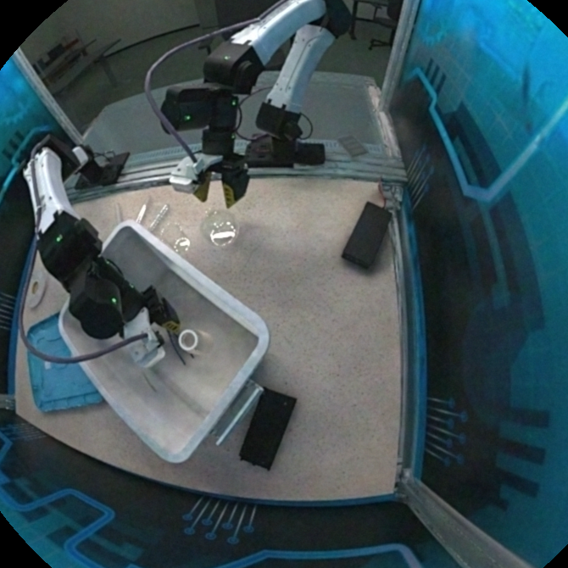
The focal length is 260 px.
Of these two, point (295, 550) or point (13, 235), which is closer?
point (295, 550)

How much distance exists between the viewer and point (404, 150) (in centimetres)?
56.8

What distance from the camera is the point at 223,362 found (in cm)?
45.4

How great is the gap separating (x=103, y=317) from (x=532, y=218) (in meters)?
0.510

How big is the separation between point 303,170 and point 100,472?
0.861 m

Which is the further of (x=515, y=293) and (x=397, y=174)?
(x=397, y=174)

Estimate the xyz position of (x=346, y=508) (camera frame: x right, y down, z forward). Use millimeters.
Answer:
(115, 437, 350)

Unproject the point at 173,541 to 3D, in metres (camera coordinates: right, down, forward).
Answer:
(-0.176, 0.383, 0.216)

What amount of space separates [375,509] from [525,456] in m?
0.322

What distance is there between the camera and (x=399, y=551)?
195 mm

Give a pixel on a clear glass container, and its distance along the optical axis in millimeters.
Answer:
(225, 229), 486 millimeters

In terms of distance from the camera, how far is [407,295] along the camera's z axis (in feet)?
1.880

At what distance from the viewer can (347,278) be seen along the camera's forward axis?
1.623ft

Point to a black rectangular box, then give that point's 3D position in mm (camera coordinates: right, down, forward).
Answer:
(354, 253), at (137, -61, 479)

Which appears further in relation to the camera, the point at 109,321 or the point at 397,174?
the point at 397,174

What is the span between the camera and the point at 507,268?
231mm

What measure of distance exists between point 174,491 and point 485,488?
558 millimetres

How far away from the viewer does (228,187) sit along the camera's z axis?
0.402m

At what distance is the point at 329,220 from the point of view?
536 mm

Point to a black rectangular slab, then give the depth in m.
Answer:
(256,450), 0.391 m

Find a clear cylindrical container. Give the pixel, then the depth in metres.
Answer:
(202, 346), 0.410 metres
